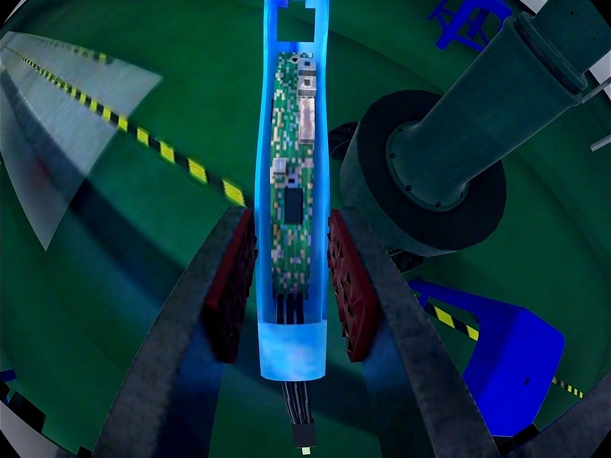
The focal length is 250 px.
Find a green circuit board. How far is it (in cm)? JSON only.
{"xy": [298, 160], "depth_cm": 8.2}
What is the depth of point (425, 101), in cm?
61.1
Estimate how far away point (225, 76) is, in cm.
90.6
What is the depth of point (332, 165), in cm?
84.8
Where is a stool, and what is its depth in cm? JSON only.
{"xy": [522, 341], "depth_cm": 32.4}
